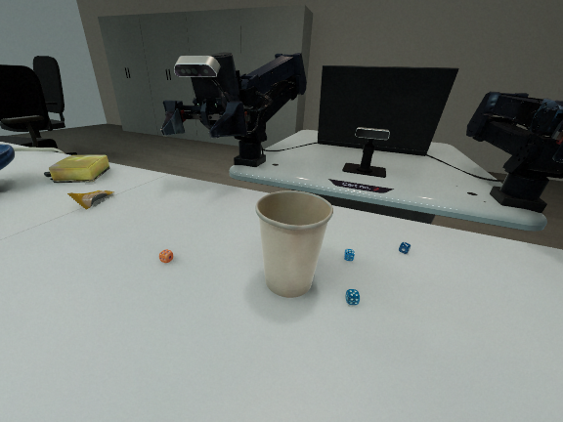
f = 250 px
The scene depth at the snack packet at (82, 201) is 0.402 m.
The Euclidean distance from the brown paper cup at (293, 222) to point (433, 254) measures 0.209 m.
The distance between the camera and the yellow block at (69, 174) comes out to 0.493 m.
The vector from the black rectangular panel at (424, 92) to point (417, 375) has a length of 0.806 m.
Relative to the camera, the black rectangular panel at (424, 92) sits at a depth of 0.759 m.
